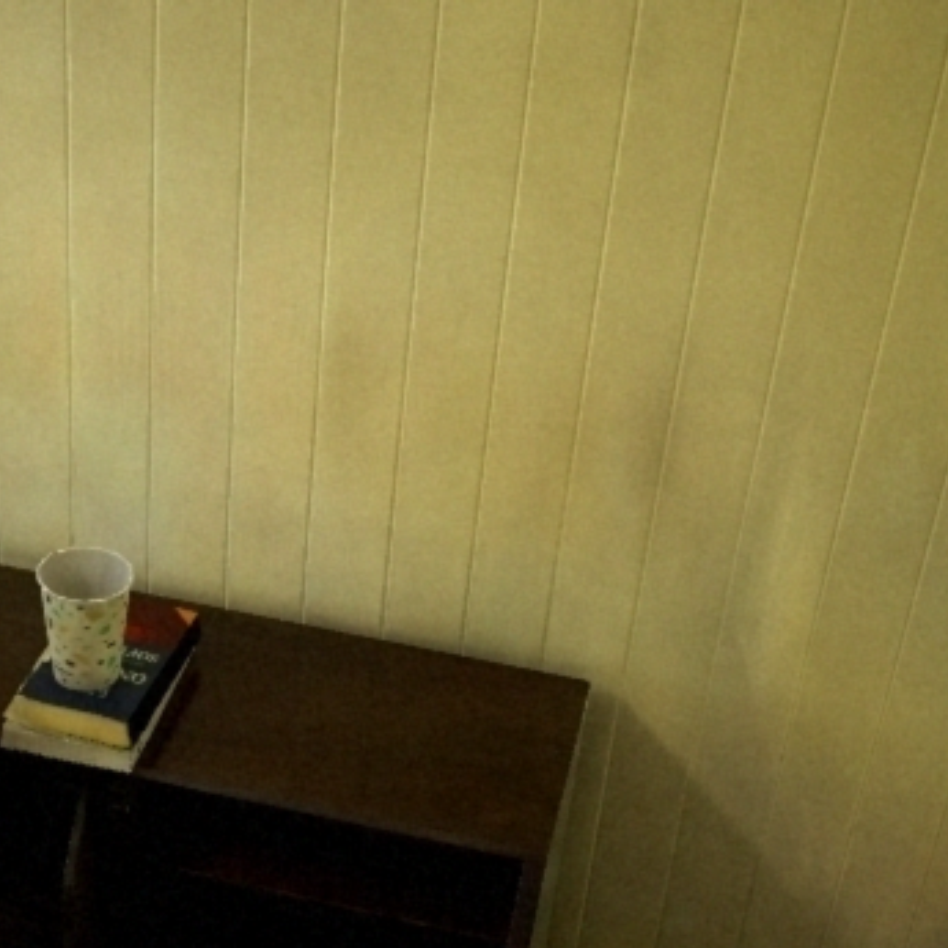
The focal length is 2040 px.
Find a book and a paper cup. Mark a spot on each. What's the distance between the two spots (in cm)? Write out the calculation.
Book: at (155, 622), depth ≈ 197.2 cm
Paper cup: at (83, 658), depth ≈ 184.2 cm
Offset across the image ≈ 5.9 cm
Depth offset = 197.2 − 184.2 = 13.0 cm
Total distance = √(offset across the image² + depth offset²) = √(5.9² + 13.0²) = 14.3 cm
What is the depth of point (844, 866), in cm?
210.7
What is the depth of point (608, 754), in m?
2.10
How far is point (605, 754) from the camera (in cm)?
210.3
